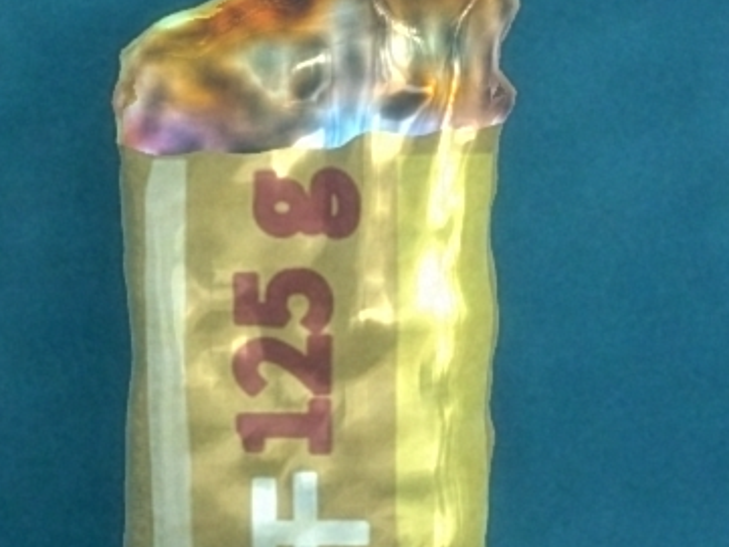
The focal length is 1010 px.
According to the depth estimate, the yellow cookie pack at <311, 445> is 11.9 centimeters from the camera.
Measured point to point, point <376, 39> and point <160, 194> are 3.0 centimeters apart.
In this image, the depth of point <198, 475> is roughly 11.8 centimeters.
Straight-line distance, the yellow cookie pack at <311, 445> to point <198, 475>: 1.4 centimeters.
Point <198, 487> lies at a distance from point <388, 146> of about 4.6 centimeters.
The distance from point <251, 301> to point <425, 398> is 2.3 centimeters.
